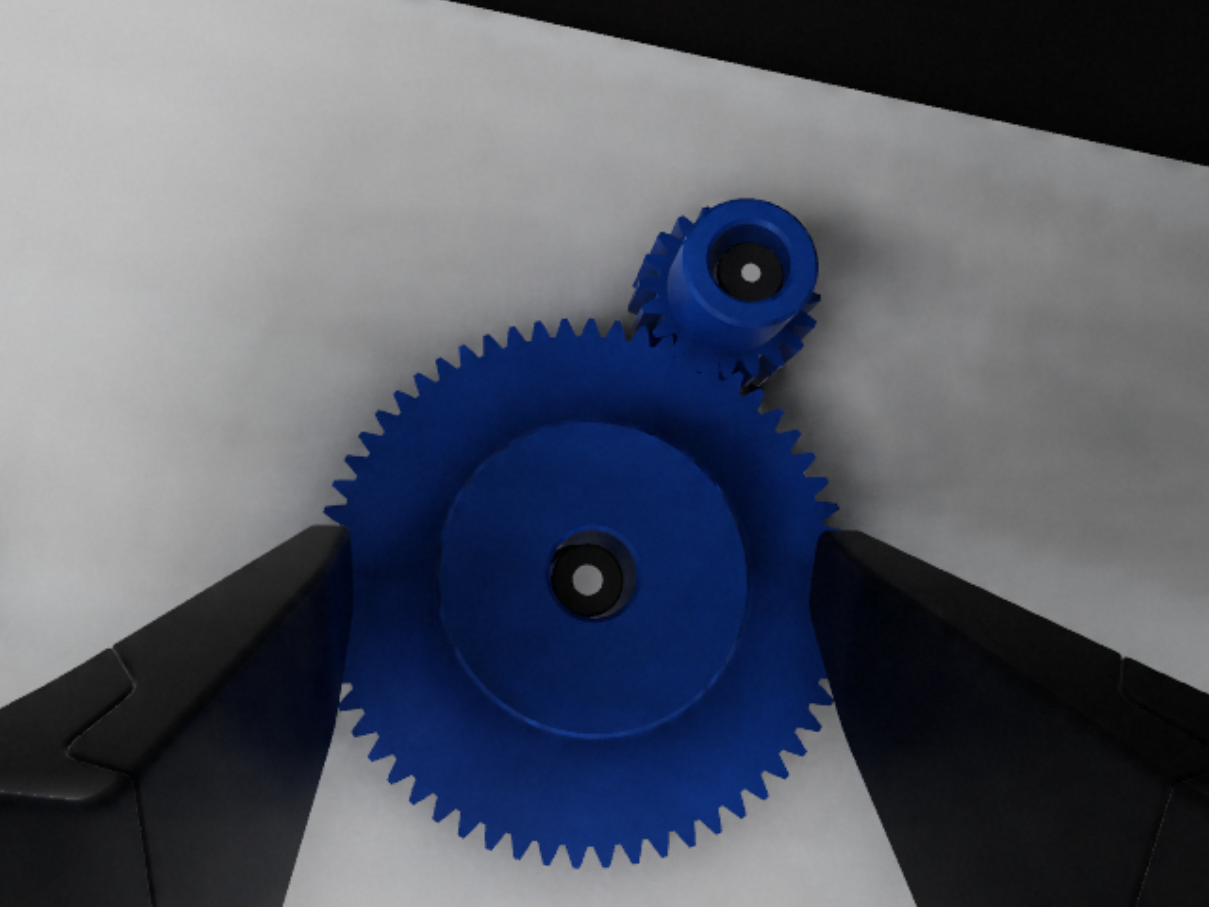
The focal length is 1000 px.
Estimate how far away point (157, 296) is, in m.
0.132
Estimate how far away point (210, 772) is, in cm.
6.9
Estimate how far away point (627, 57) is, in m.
0.141
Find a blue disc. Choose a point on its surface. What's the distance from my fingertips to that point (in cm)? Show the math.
Where the fingertips would meet: pixel (582, 573), depth ~ 11.1 cm
Blue disc: pixel (506, 679), depth ~ 10.3 cm
Ahead = object depth - fingertip depth = 10.3 - 11.1 = -0.8 cm
Right of the fingertips ~ -0.8 cm
Down from the fingertips ~ 1.0 cm
Straight-line distance = sqrt(ahead**2 + right**2 + down**2) = sqrt((-0.8)**2 + (-0.8)**2 + 1.0**2) = 1.5 cm
